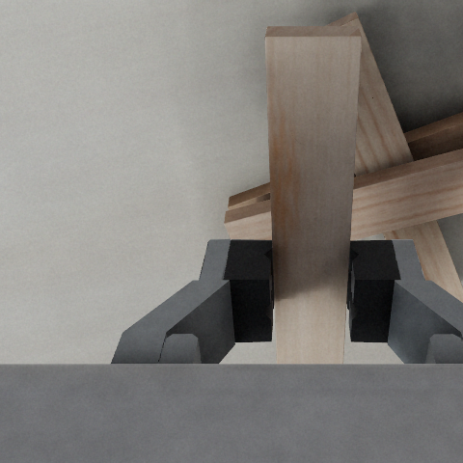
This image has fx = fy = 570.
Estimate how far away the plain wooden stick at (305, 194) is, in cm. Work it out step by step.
Real size: about 1.7 cm
Edge pixels: (270, 194), (353, 194)
Apparent size = 353 - 270 = 83 px
Depth = focal length * real size / apparent size = 570 * 1.7 / 83 = 11.7 cm
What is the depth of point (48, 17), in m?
0.158
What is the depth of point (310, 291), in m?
0.135
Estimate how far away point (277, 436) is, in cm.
7.4
